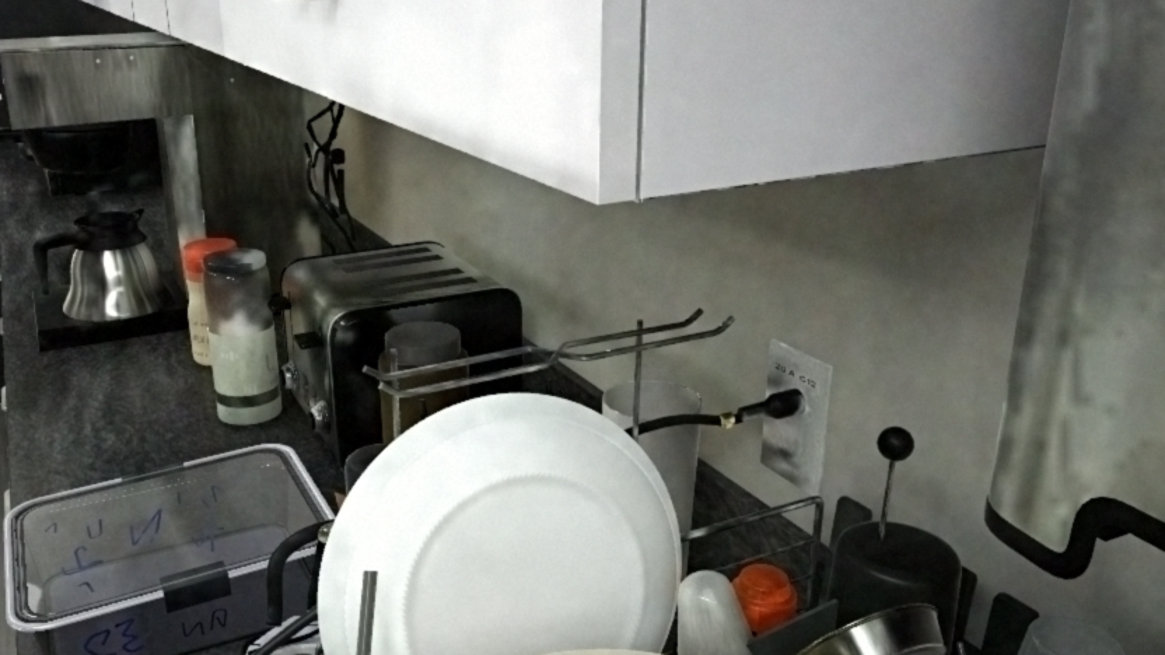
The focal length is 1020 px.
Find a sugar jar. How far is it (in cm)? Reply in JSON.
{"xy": [247, 335], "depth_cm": 125.0}
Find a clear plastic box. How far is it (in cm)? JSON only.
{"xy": [182, 539], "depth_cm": 89.4}
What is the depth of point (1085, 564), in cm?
38.7
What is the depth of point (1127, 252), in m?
0.354
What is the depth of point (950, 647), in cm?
63.5
